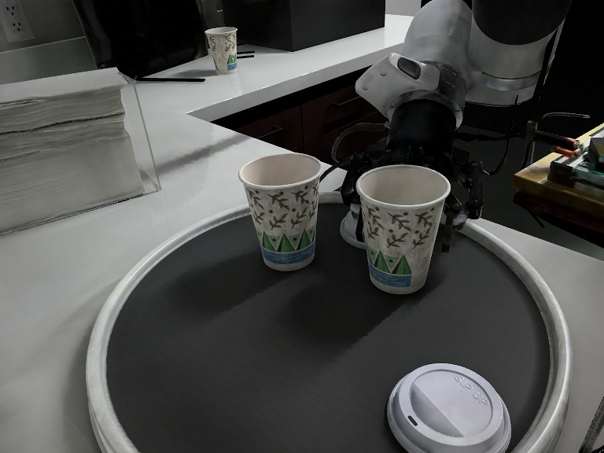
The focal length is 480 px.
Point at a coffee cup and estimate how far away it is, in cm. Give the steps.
Location: (384, 191)
Edges: (375, 286), (409, 165)
Size in the image = √((409 - 375)² + (286 - 165)²) = 126 px
Actual size ≈ 13.1 cm
Distance = focal length · actual size / size in the image = 480 · 13.1 / 126 = 49.9 cm
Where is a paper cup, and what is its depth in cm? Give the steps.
Location: (219, 41)
Edges: (220, 27), (220, 74)
Size in the image = 74 - 27 = 47 px
Actual size ≈ 13.5 cm
Distance = focal length · actual size / size in the image = 480 · 13.5 / 47 = 137.9 cm
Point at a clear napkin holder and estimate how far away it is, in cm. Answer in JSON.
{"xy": [123, 108], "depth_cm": 69.7}
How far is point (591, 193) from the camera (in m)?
0.838
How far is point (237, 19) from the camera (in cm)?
169.5
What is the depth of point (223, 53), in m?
1.345
